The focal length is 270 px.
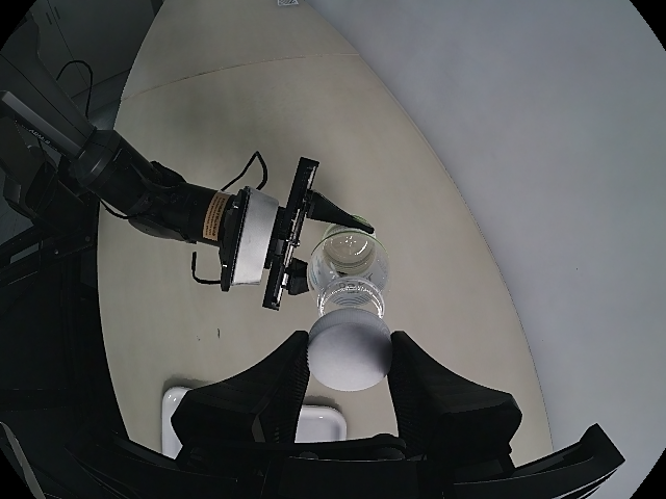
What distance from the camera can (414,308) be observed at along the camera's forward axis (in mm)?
390

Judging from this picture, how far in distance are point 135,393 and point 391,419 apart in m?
0.386

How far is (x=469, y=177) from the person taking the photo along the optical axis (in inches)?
17.56

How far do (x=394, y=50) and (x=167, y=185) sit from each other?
0.578 metres

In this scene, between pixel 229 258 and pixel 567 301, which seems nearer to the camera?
pixel 229 258

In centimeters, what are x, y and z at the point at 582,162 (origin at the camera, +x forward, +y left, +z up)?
(22.4, -32.0, 11.2)

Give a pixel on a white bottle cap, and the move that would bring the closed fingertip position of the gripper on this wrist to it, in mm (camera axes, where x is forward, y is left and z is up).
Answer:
(348, 333), offset (-12, 2, 12)

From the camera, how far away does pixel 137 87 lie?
1.666 feet

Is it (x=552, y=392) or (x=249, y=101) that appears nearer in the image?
(x=552, y=392)

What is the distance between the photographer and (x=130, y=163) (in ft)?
0.572

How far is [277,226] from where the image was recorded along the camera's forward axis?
0.779 feet

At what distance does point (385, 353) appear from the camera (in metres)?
0.107

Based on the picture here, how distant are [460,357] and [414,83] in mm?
549

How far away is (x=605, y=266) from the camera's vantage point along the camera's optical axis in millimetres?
222

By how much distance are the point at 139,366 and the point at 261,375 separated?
0.379 metres

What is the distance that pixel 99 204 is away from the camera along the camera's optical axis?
390 millimetres

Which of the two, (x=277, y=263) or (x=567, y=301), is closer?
(x=277, y=263)

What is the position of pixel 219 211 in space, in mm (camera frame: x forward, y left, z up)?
(232, 106, 35)
